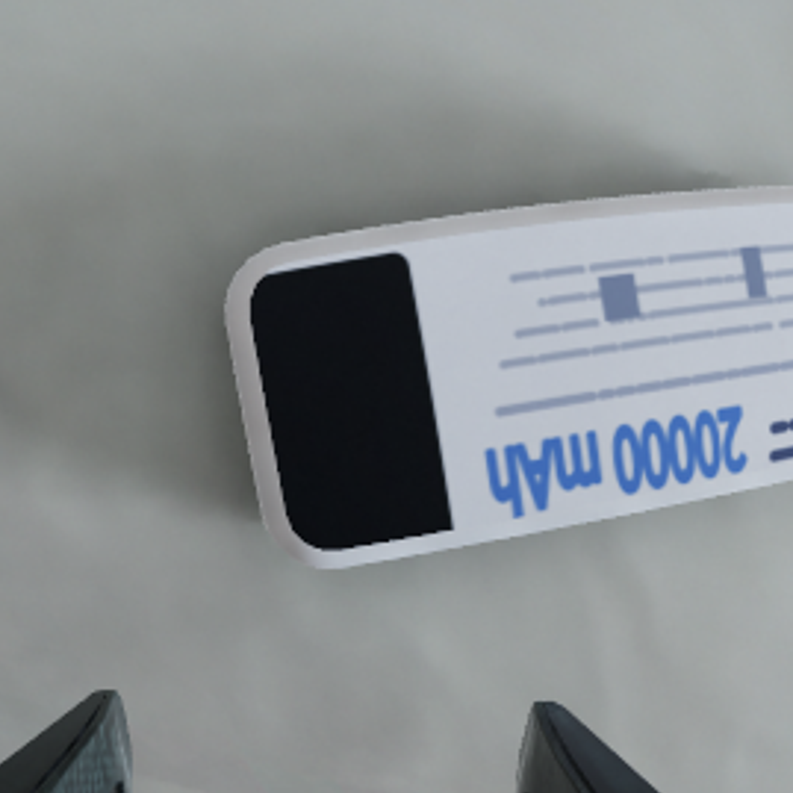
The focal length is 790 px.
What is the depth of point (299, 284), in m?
0.147
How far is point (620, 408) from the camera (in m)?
0.151
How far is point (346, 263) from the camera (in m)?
0.147
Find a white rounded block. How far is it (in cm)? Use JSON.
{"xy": [375, 458], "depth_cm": 15.2}
